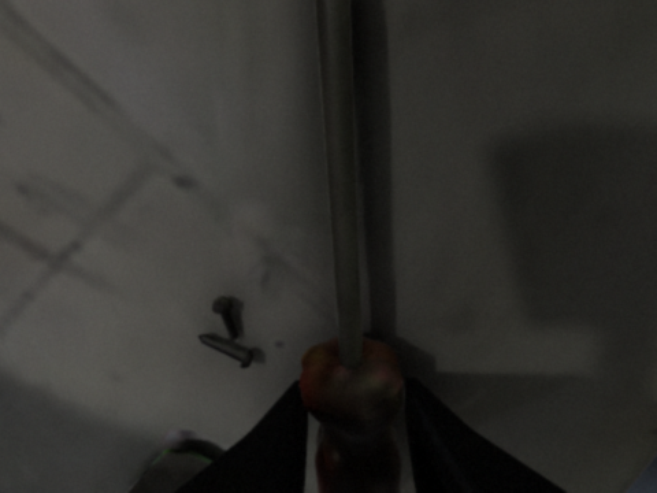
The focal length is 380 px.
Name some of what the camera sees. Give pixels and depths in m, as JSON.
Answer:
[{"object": "screw", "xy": [247, 362], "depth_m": 0.106}, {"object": "red screwdriver", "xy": [366, 369], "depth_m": 0.089}]

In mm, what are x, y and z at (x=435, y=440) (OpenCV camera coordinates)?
(22, 39, 76)

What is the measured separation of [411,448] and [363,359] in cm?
3.2

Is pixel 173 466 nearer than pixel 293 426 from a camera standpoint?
No

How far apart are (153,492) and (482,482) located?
0.422 feet

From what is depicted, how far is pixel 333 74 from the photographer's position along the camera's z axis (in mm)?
61

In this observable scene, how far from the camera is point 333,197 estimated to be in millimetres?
71

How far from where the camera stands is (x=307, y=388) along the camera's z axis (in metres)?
0.089

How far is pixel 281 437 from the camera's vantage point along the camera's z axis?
75 millimetres

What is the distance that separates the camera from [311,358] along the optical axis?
0.095 meters

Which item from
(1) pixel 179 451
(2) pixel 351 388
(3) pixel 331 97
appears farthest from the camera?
(1) pixel 179 451

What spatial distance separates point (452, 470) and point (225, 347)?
0.216 feet

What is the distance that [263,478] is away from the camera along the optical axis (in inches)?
2.44

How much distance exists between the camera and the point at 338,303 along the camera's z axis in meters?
0.082

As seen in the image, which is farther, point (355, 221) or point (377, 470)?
point (377, 470)

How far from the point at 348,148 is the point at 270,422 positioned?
0.059 meters

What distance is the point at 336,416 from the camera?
0.086 metres

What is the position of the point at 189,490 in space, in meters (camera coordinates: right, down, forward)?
(-0.021, 0.038, 0.059)
